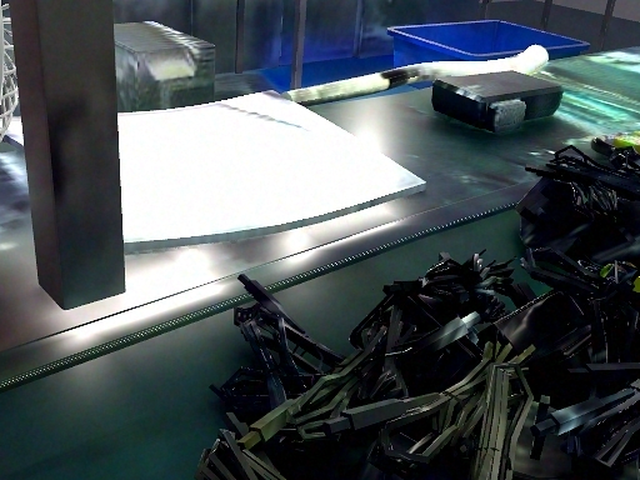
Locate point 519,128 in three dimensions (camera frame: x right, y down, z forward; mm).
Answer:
(225, -126, 841)

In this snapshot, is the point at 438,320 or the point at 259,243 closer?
the point at 438,320

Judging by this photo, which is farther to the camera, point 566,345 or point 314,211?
point 314,211

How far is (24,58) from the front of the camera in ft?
1.283

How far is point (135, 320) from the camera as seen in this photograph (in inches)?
17.04

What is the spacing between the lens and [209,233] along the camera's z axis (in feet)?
1.736

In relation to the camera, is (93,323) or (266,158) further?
(266,158)

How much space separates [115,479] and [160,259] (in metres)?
0.200

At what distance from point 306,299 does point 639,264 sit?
0.240 m

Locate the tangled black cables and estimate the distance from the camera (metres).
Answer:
[265, 301], 0.418 metres

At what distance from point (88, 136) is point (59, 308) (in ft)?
0.352

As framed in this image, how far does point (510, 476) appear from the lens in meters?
0.276

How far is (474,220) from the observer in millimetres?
606

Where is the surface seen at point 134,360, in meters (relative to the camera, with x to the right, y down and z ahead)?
(-0.101, 0.066, 0.406)

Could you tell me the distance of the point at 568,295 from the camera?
41.7 centimetres

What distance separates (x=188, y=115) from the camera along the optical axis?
76.7cm

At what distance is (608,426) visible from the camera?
0.314 meters

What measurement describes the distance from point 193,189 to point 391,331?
292mm
